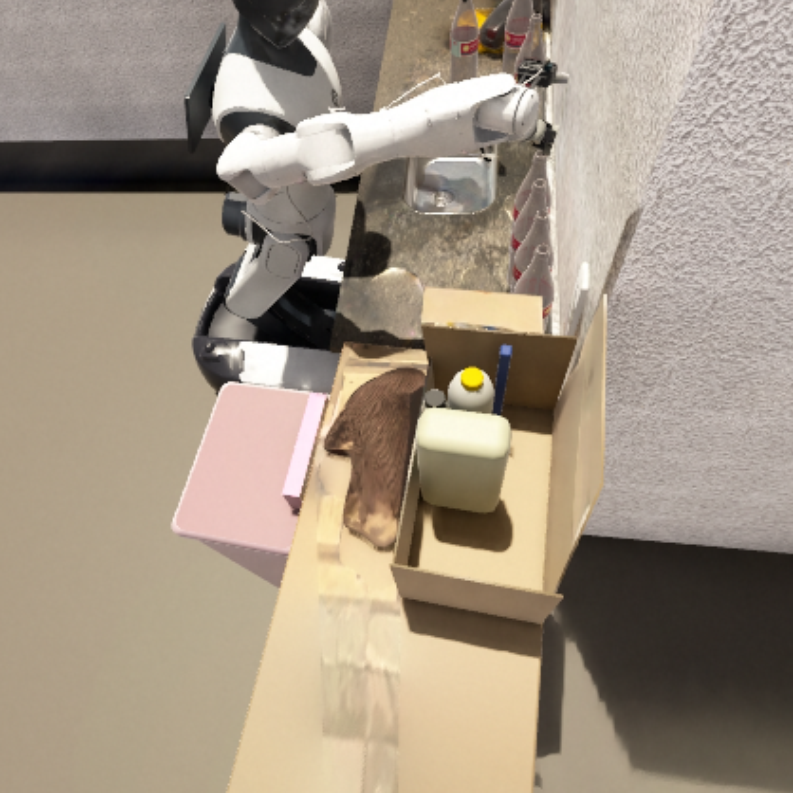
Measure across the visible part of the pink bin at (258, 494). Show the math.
Physical size: about 42.7 cm
Opposite edges: (225, 556), (270, 387)
Size in pixels = sqrt((270 - 225)^2 + (556 - 387)^2) = 175 px
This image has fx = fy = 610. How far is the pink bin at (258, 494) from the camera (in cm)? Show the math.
Distance = focal length * physical size / size in pixels = 610 * 42.7 / 175 = 148.8 cm
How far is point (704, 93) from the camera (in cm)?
66.2
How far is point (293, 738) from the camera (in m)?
1.03
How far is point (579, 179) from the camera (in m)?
1.22
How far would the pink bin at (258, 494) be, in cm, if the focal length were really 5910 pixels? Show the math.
Distance = focal length * physical size / size in pixels = 5910 * 42.7 / 175 = 1442.0 cm
